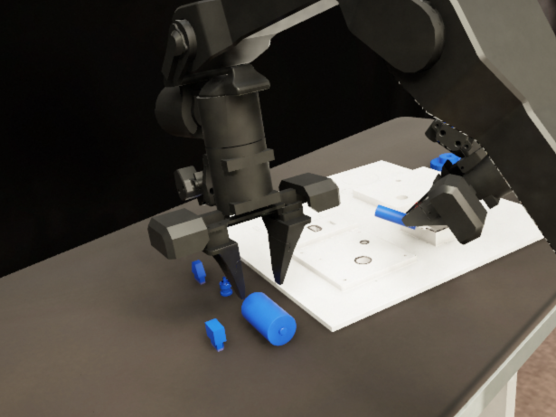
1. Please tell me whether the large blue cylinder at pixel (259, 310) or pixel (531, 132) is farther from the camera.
the large blue cylinder at pixel (259, 310)
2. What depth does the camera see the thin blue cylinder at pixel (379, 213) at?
66.5 cm
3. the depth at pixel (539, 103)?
27.8 cm
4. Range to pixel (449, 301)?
60.4 cm
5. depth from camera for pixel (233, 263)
53.1 cm
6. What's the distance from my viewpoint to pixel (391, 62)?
30.3 cm
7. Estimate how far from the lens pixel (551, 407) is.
147.9 cm
